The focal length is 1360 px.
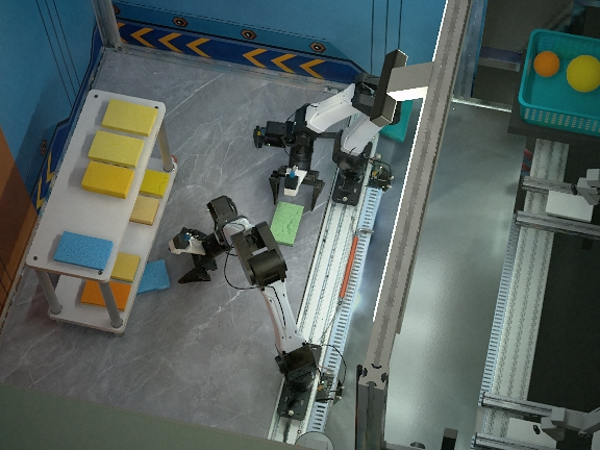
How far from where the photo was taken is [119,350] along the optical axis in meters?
3.418

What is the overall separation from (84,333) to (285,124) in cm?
73.6

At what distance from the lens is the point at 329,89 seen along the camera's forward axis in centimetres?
379.1

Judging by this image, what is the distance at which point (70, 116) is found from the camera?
3.743 m

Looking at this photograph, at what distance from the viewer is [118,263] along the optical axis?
3.440 m

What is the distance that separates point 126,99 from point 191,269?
1.564ft

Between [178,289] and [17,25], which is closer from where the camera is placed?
[17,25]

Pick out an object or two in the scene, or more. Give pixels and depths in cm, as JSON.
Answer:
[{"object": "red rod", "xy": [343, 286], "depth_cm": 346.7}, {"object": "yellow cleaning sponge", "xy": [93, 177], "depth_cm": 322.3}, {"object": "yellow ball", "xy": [585, 74], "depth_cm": 361.3}, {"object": "green cleaning sponge", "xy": [292, 217], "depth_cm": 356.4}, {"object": "blue cleaning sponge", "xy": [94, 253], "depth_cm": 314.3}]

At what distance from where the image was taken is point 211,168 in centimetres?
366.4

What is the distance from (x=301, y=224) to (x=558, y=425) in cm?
88.5

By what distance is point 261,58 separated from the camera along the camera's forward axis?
3832 mm

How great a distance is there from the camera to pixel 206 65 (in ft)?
12.725

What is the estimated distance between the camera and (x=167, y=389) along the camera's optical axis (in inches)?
132.56

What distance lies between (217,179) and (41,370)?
2.257ft

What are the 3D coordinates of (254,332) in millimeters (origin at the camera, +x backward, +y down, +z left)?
(-3432, 272, 114)

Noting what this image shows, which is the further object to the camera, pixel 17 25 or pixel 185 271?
pixel 185 271

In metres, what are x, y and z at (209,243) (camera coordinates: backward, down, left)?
(-3.375, 0.045, 0.223)
